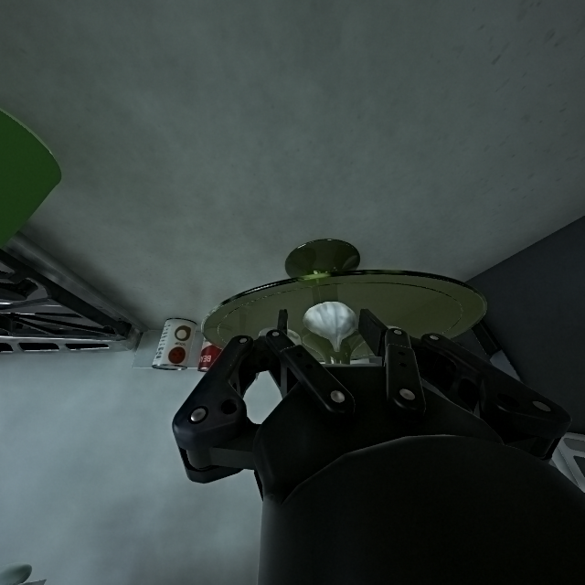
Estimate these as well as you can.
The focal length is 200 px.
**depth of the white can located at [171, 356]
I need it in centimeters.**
Estimated at 44.3 cm.

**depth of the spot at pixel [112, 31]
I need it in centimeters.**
Estimated at 11.2 cm.

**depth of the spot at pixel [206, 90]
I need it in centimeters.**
Estimated at 13.3 cm.

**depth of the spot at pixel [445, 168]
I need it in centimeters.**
Estimated at 18.2 cm.

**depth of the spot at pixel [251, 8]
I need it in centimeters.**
Estimated at 10.6 cm.

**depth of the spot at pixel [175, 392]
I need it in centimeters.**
Estimated at 51.2 cm.

